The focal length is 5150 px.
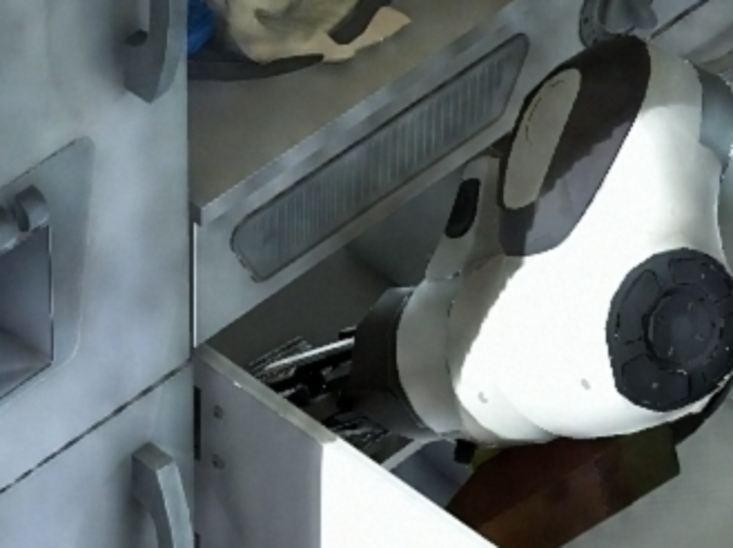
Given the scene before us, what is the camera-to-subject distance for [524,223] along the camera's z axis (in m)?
2.275

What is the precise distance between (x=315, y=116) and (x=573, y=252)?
0.143 metres

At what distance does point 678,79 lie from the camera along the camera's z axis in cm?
228.0

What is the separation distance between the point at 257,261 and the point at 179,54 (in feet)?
0.642

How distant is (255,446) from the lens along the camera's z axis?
7.656ft

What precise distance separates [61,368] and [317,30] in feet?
0.702

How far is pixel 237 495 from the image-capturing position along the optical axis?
2.366 metres

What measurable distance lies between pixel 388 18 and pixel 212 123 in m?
0.106

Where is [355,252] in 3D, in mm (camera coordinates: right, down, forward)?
(-6, -11, 2635)

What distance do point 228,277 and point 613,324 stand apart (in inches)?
7.84

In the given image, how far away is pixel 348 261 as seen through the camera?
103.63 inches

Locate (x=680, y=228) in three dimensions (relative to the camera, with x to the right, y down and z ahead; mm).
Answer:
(136, -20, 2237)

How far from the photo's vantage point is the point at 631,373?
2.220 m

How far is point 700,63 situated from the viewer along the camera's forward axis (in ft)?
8.255

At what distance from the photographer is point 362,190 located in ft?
7.759

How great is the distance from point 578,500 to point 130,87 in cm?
34.8

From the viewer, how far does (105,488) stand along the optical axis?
232.4 centimetres

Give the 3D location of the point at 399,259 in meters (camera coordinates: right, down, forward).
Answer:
(0.017, -0.007, 2.609)
